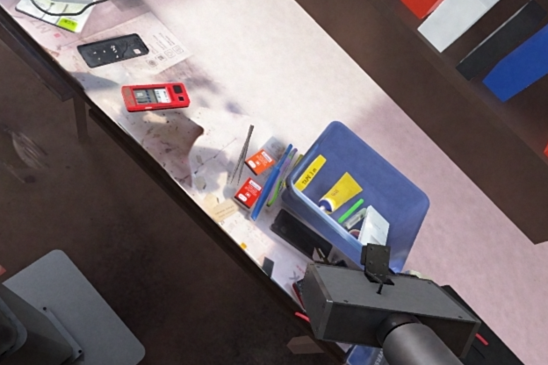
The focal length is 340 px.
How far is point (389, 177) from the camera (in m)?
0.665
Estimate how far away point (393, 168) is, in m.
0.652
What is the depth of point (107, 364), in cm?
109.6
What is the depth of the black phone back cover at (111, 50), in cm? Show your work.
Real span ≈ 12.0 cm
Opposite edges: (82, 57), (144, 43)
Span in pixels = √((144 − 82)² + (57 − 43)²) = 64 px
Distance = focal length × real span / span in pixels = 340 × 12.0 / 64 = 63.8 cm
